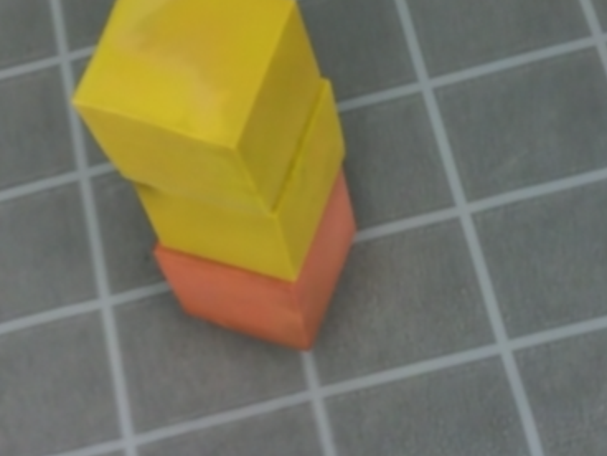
The orange cube seen at [294, 309] and point [388, 20] sit about 100 millimeters from each other.
Point [536, 301] lies at a distance from point [533, 177] of about 34 millimeters.
Measured point to point, point [368, 448] and point [449, 341] are 34 millimeters apart.
